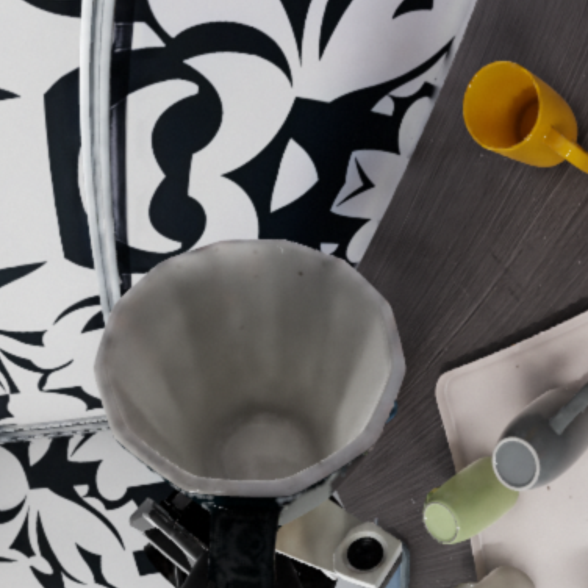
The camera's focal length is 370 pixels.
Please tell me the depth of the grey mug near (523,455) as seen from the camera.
24.8 centimeters from the camera.

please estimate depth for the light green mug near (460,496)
Close to 32.5 centimeters.

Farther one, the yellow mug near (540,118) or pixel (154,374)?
the yellow mug near (540,118)

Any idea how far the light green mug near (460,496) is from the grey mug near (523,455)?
About 11.1 centimeters, straight-line.

